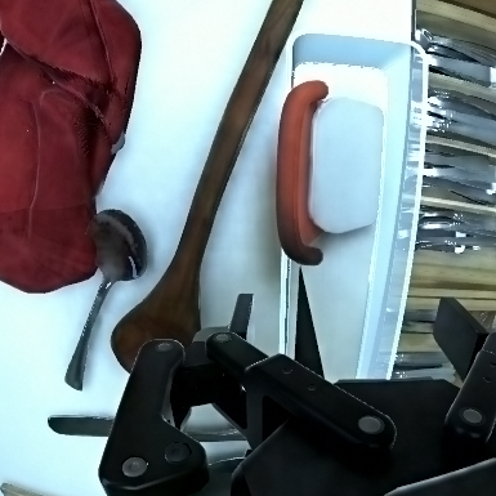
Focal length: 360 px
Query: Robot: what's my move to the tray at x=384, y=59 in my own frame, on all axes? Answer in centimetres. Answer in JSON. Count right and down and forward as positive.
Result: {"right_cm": 2.0, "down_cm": -11.9, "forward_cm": 2.4}
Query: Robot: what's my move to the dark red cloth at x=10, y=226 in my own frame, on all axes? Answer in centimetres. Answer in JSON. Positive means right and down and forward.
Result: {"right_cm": -20.1, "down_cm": -3.8, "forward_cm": 2.8}
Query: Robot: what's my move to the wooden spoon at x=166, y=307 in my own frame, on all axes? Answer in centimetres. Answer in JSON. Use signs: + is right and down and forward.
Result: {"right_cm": -10.0, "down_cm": 2.1, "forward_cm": 3.7}
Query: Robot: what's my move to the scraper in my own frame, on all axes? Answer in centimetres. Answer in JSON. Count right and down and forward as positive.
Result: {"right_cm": -0.2, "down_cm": -6.0, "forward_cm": 1.8}
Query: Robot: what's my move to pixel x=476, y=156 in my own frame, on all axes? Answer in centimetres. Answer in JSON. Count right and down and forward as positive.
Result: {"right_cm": 19.3, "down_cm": -7.6, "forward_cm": 22.5}
